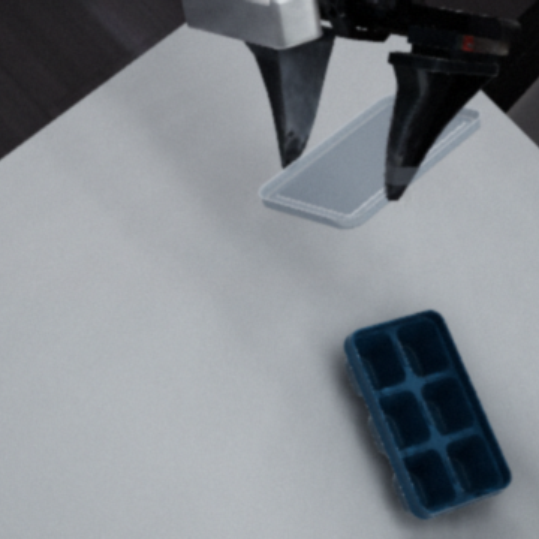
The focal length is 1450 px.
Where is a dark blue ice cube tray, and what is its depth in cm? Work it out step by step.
Location: (400, 385)
Endpoints: (387, 322), (463, 507)
Apparent span = √((463 − 387)² + (507 − 322)²) = 200 px
True span ≈ 11.4 cm
Distance from the camera = focal length × true span / apparent span = 1450 × 11.4 / 200 = 82.7 cm
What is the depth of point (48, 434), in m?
0.750
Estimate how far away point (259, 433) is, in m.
0.797
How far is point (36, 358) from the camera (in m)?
0.765
